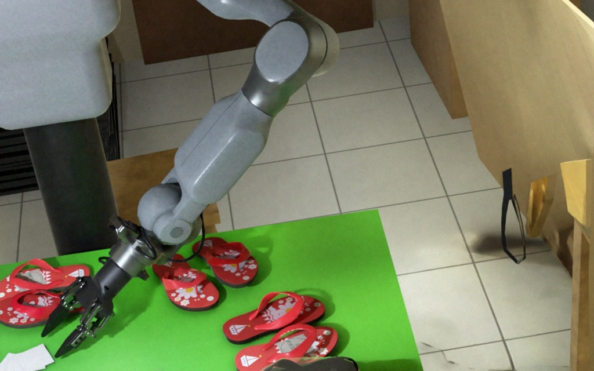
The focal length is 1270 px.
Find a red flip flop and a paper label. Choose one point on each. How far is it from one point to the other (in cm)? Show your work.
Red flip flop: pixel (273, 313), depth ≈ 209.9 cm
Paper label: pixel (34, 359), depth ≈ 208.0 cm
Offset in the image plane ≈ 39.8 cm
Depth offset = 209.9 − 208.0 = 1.9 cm
Total distance = √(offset in the image plane² + depth offset²) = √(39.8² + 1.9²) = 39.8 cm
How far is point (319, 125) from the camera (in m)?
3.919
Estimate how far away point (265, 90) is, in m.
1.933
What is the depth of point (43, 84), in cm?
212.7
